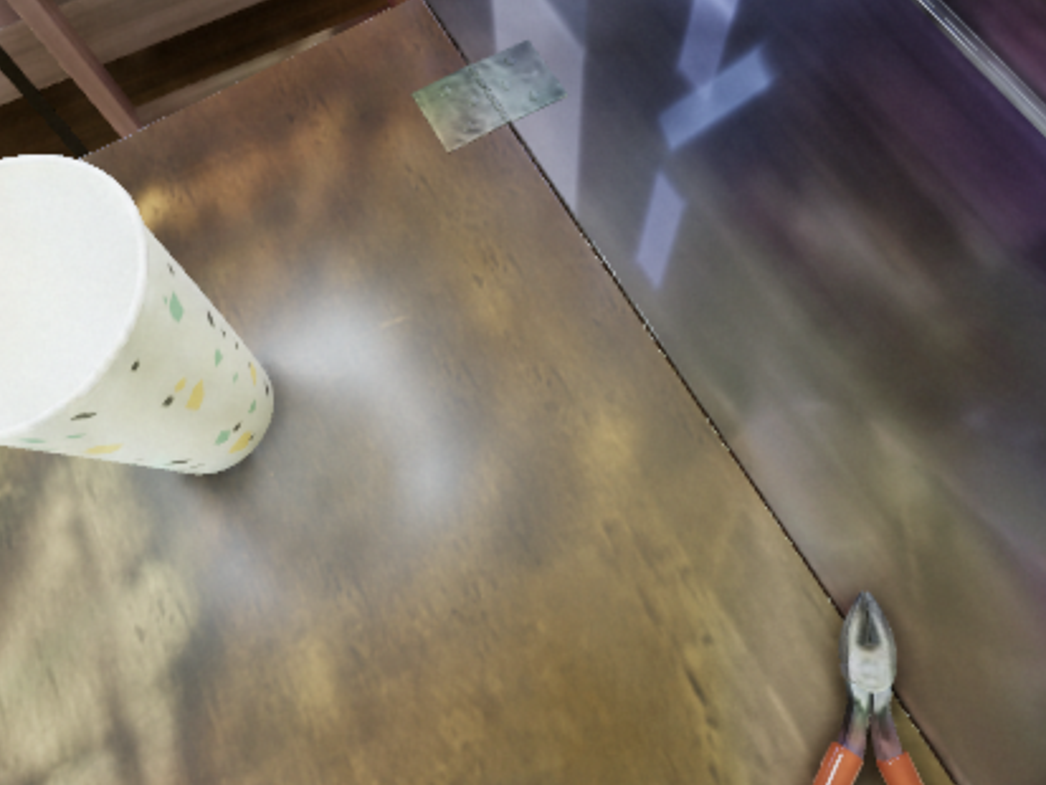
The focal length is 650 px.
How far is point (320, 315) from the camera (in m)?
0.30
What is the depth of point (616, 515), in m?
0.27
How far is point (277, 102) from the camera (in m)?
0.34
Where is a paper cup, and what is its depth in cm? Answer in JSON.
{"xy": [130, 365], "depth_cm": 18.5}
